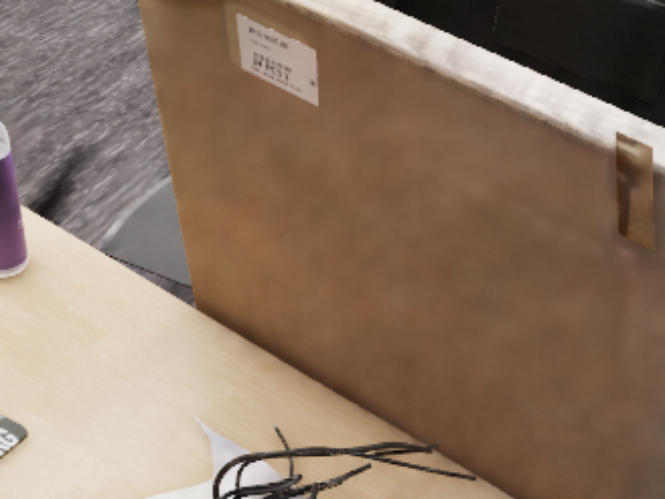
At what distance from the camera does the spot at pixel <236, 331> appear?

roughly 93.4 cm

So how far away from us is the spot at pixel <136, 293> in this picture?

roughly 95.9 cm

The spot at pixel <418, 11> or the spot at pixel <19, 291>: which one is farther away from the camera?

the spot at pixel <418, 11>

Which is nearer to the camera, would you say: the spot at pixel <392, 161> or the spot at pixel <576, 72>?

the spot at pixel <392, 161>

